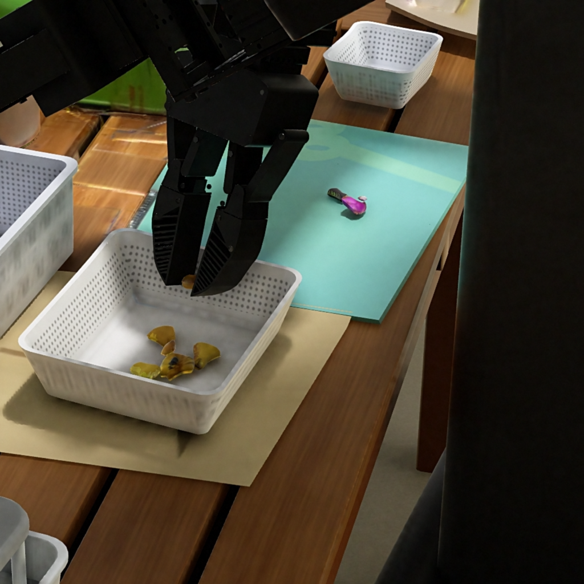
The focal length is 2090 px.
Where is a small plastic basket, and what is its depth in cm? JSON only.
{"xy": [373, 68], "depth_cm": 166.9}
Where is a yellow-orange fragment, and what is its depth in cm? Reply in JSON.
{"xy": [177, 363], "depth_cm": 134.4}
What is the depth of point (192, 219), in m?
1.37
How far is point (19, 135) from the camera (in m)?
1.62
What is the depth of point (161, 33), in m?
1.00
